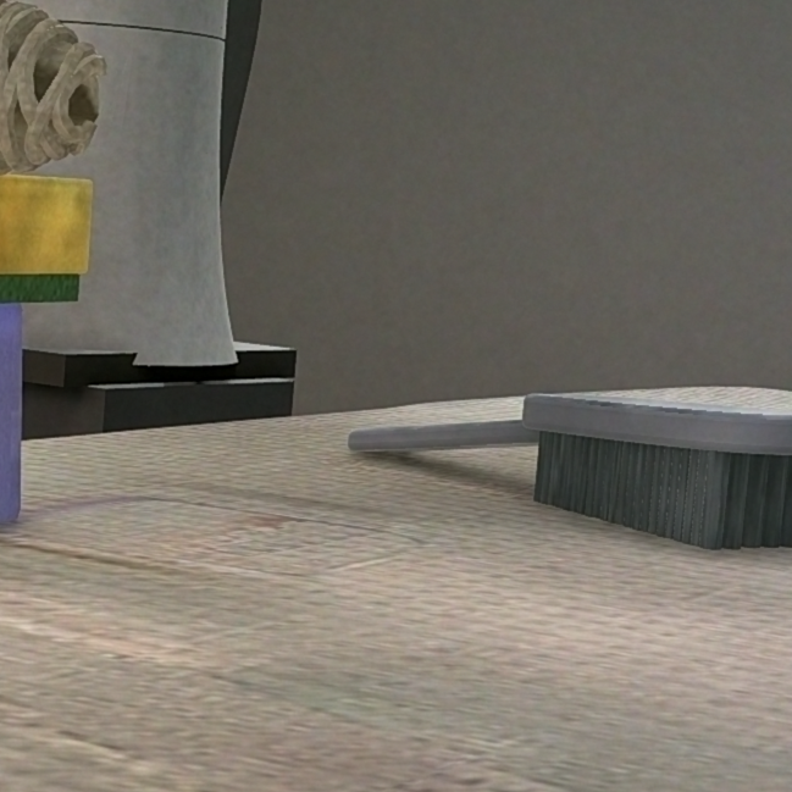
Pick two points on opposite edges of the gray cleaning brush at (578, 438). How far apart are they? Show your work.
Actual size ≈ 3.3 cm
Edges: (572, 511), (582, 395)
Size in the image = √((582 − 572)² + (511 − 395)²) = 116 px
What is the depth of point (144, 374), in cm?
101.0
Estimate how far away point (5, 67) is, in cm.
52.7
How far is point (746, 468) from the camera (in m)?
0.614
